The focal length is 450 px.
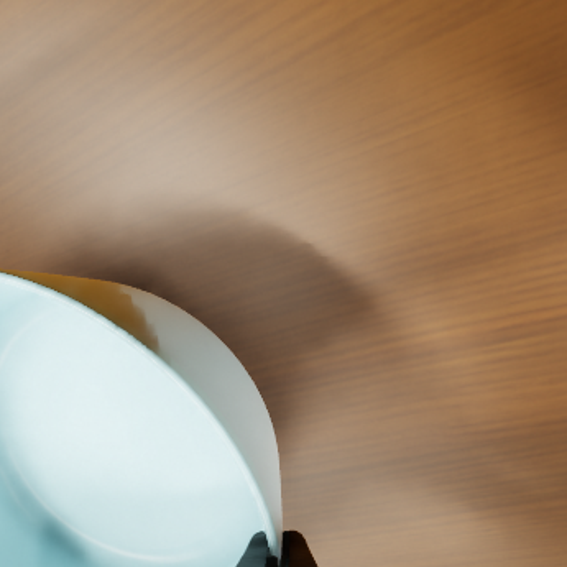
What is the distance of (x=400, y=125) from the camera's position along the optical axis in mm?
111

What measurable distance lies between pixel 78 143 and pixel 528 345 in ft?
0.429

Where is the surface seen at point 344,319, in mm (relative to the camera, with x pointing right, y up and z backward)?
(17, -11, -124)

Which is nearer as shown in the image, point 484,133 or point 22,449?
point 484,133

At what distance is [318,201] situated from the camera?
0.389 ft

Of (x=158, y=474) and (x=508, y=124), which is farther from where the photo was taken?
(x=158, y=474)

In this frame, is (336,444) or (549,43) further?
(336,444)

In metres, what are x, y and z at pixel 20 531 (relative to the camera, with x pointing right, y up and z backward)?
(-0.086, -0.082, -0.136)

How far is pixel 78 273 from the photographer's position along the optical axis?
0.138 meters

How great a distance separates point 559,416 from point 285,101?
10.8cm

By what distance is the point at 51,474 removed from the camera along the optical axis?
0.140 m

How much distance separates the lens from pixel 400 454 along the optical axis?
0.130 metres

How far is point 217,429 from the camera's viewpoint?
0.072 m

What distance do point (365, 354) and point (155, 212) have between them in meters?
0.070

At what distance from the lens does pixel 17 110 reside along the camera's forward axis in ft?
0.426

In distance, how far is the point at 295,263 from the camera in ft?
0.405

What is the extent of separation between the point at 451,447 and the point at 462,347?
3.1 centimetres

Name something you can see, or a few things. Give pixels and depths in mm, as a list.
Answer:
- light blue bowl (27, 414): 137 mm
